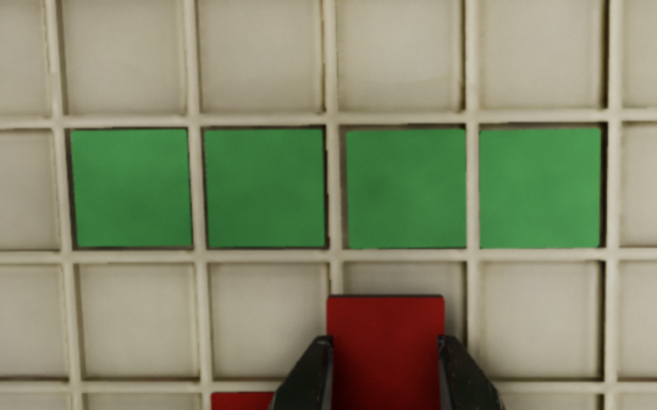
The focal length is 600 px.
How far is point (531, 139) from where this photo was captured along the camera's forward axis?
120 mm

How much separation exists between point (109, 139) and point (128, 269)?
0.093ft

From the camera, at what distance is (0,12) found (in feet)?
0.436

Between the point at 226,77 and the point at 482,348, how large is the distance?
0.262 feet

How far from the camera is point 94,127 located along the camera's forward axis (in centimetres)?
13.1

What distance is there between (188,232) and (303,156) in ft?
0.096

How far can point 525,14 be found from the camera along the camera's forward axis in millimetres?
120

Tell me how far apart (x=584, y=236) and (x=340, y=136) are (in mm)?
55

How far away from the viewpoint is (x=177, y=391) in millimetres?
137

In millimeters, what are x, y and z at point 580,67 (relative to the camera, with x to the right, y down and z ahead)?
(52, -28, 120)

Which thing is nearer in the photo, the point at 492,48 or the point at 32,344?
the point at 492,48

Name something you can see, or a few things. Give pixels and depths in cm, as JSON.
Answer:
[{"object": "red tile", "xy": [395, 364], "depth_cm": 12.7}, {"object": "green tile", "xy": [406, 201], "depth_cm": 12.5}]

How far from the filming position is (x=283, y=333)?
135mm

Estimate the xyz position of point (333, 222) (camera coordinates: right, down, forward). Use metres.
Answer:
(0.001, 0.004, 0.128)

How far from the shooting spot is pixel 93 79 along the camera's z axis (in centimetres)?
13.2

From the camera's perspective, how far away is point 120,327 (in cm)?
13.9
